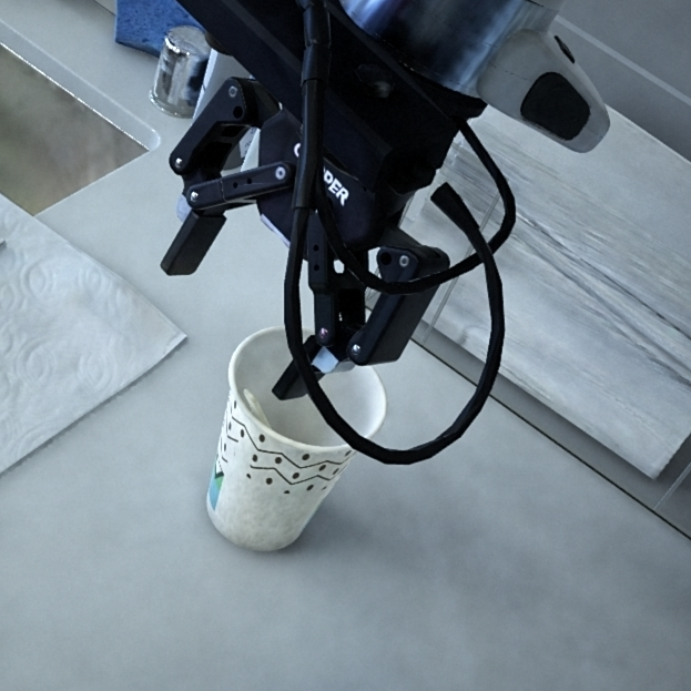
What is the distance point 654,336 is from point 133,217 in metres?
0.372

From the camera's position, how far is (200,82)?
0.993 m

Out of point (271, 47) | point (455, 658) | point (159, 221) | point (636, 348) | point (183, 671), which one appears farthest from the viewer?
point (159, 221)

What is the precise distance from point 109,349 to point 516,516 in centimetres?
28.4

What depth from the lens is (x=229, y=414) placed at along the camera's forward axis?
69.6 cm

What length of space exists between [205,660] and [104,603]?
63 mm

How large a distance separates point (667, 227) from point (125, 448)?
356 mm

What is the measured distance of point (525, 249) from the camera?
2.808 feet

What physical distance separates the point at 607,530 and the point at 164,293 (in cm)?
33.7

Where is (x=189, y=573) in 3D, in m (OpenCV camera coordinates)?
(-0.088, 0.129, 0.725)

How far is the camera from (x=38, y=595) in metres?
0.686

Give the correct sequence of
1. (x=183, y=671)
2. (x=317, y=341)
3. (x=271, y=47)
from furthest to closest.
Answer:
(x=183, y=671)
(x=317, y=341)
(x=271, y=47)

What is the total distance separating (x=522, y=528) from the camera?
32.55 inches

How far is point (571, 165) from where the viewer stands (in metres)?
0.796

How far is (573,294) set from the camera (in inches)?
33.73

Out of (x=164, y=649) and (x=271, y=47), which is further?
(x=164, y=649)

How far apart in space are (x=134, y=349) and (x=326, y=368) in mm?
269

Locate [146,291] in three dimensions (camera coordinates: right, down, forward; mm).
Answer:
(-135, -37, 868)

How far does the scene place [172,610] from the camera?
2.313 ft

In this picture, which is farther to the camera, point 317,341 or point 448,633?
point 448,633

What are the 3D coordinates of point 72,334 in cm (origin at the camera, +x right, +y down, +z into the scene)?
(-17.4, -0.7, 81.8)

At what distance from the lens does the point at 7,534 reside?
27.79 inches

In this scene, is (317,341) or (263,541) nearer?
(317,341)
